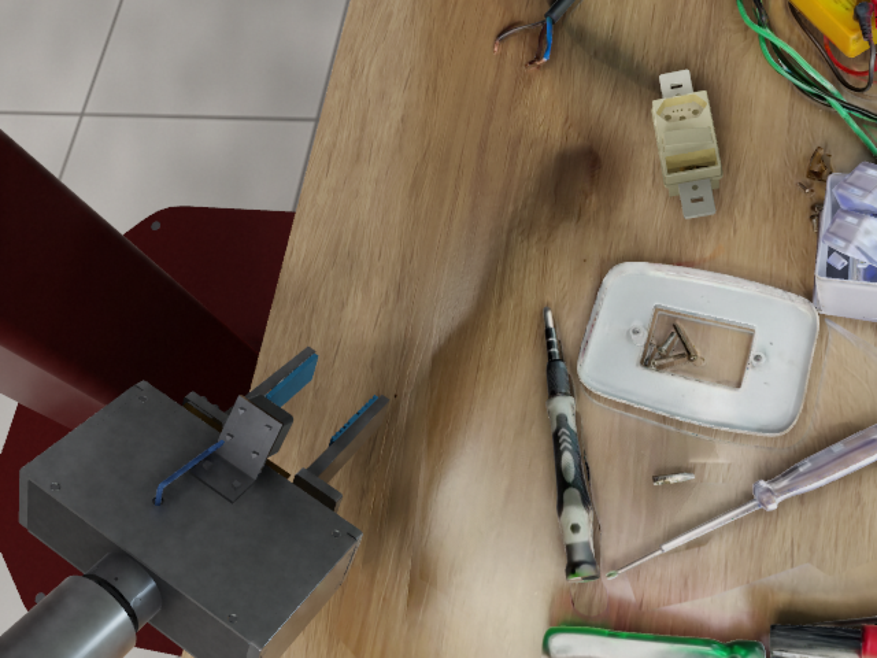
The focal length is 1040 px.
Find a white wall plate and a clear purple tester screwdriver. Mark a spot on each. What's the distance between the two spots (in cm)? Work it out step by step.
White wall plate: at (688, 400), depth ≈ 60.0 cm
Clear purple tester screwdriver: at (847, 454), depth ≈ 55.3 cm
Offset across the image ≈ 7.8 cm
Depth offset = 60.0 − 55.3 = 4.7 cm
Total distance = √(offset across the image² + depth offset²) = √(7.8² + 4.7²) = 9.1 cm
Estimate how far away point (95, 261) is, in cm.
83.8
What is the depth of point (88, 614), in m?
0.443
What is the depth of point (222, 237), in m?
1.246
